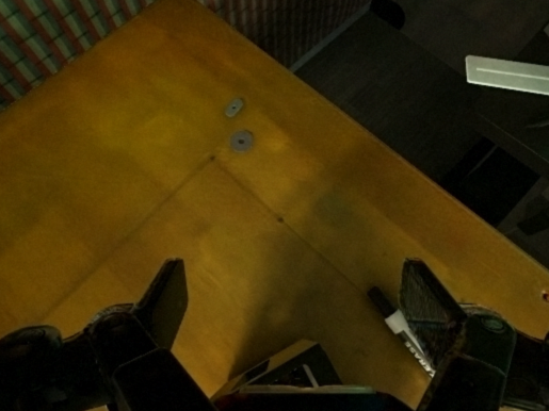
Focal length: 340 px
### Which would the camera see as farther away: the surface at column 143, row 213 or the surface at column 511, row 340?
the surface at column 143, row 213

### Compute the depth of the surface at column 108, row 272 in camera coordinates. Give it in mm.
332 millimeters

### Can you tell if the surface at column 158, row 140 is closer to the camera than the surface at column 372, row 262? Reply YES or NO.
NO

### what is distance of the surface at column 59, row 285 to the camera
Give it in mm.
327 millimeters

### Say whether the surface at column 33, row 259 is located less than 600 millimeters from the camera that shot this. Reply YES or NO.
YES

